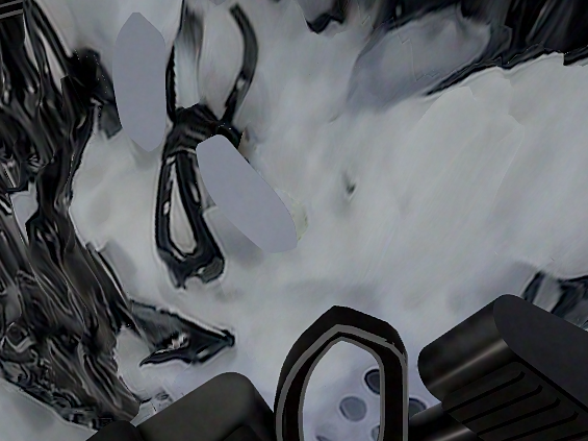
Give the depth of the flat light grey sheet located at (233, 176) relative to the camera.
(1) 300 mm
(2) 185 mm
(2) 185 mm
The spot at pixel (87, 426) is how far from the camera?
(1) 413 mm
(2) 801 mm
(1) 413 mm
How far away from the viewer does the spot at pixel (108, 170) sit?
(1) 369 mm
(2) 224 mm
(2) 224 mm
Distance between the flat light grey sheet located at (233, 176) and the spot at pixel (108, 170) please
(1) 43 mm
(2) 74 mm
(2) 74 mm
What depth would a depth sensor at the camera report for the spot at pixel (321, 128)?
(1) 101 mm
(2) 171 mm
(3) 289 mm
(4) 489 mm
(2) 171 mm
